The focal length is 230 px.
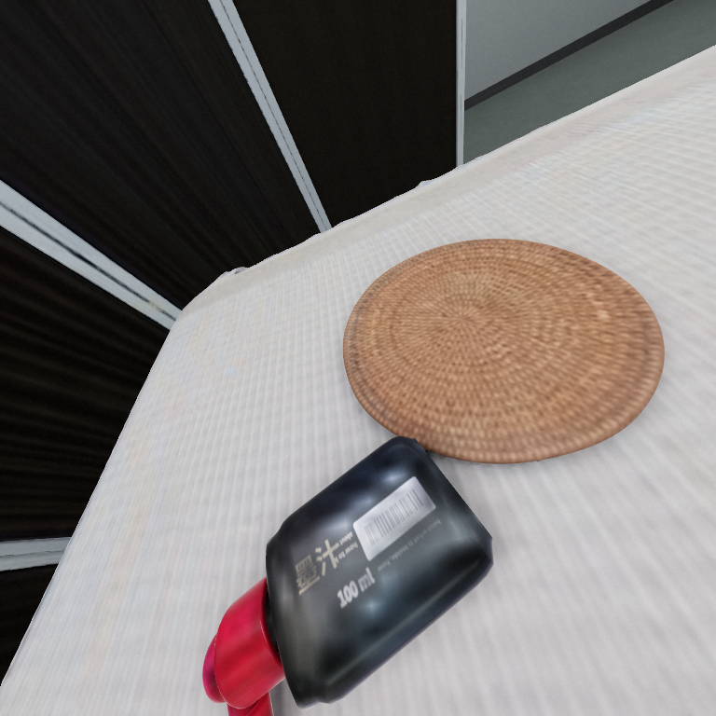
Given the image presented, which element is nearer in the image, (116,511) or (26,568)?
(116,511)

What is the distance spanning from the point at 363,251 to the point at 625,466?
0.230 metres

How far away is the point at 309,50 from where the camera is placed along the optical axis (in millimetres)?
540

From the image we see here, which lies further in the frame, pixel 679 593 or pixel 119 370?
pixel 119 370

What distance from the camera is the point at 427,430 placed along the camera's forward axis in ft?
0.359

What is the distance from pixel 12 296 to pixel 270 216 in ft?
1.736

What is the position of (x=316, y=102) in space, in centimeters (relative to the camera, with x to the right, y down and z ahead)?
(-11.1, -68.4, 60.2)

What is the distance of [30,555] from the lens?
46.0cm

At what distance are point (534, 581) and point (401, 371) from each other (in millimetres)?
95

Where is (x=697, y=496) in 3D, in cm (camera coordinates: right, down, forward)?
(11.6, 4.7, 7.7)

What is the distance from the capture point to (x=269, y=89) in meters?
0.556

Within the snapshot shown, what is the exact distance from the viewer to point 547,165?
7.96 inches

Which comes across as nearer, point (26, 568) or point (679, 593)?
point (679, 593)

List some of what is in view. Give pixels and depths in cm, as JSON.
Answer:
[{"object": "small black bottle", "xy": [406, 561], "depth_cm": 6.8}, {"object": "brown round woven coaster", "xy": [492, 367], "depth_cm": 11.5}]

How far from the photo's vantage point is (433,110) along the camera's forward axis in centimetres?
69.6

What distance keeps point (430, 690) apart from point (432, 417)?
3.53 inches

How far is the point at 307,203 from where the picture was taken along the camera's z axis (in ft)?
2.444

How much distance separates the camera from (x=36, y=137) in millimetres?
342
